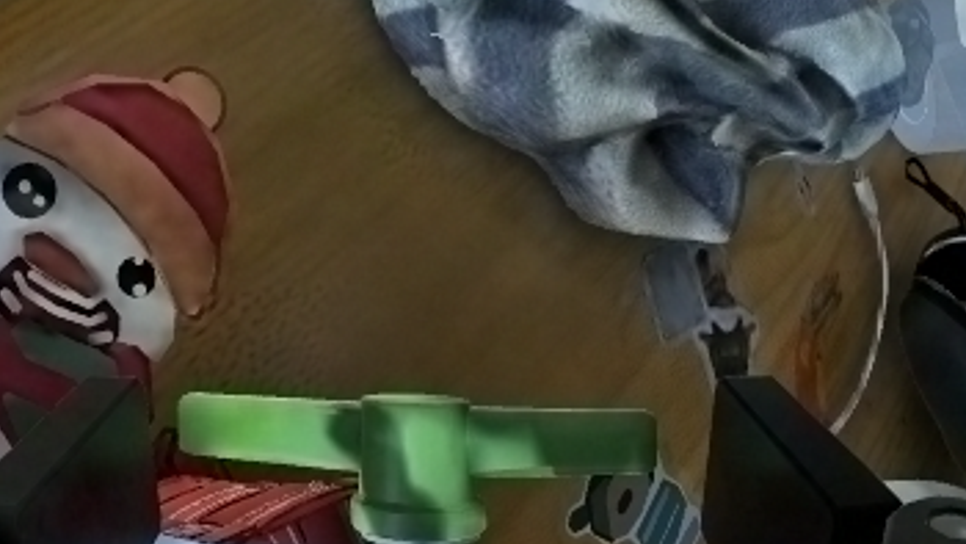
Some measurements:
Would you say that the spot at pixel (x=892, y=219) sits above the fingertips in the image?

Yep.

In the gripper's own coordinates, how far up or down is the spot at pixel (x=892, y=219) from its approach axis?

For the arm to point straight at the spot at pixel (x=892, y=219), its up/down shift in the tool frame is 19mm down.

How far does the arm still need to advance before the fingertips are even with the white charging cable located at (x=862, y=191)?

Still 270mm.

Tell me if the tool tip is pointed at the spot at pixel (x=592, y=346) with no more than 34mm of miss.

Nope.

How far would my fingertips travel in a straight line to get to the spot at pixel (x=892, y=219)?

Looks like 371mm.

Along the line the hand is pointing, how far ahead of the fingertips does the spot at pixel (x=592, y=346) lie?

160mm in the pointing direction.

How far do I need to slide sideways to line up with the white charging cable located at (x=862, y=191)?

My estimate is 193mm right.

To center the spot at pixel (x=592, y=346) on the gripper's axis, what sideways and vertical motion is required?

It's 49mm right and 38mm down in the gripper's frame.

